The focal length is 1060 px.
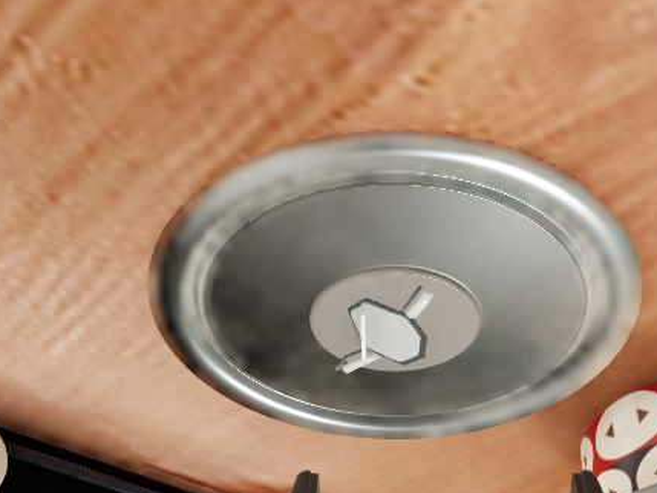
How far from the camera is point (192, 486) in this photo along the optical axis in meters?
0.288

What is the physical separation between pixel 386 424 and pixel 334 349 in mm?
36

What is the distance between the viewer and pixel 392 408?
9.86 inches

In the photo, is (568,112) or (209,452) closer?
(568,112)

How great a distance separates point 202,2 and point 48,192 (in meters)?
0.055

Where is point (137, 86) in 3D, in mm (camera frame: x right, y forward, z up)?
(-32, 181, 27)

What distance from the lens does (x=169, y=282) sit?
0.216 meters

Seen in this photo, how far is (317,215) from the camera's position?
200mm

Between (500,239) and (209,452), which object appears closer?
(500,239)

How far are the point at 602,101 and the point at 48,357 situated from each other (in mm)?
137

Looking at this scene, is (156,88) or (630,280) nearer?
(156,88)

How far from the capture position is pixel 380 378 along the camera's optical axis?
24.0cm

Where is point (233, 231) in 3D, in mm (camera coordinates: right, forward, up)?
(-18, 206, 3)

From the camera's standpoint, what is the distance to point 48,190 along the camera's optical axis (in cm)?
20.2

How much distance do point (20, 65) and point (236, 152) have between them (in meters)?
0.039

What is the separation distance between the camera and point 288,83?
179 mm

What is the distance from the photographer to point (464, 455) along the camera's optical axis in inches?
10.66
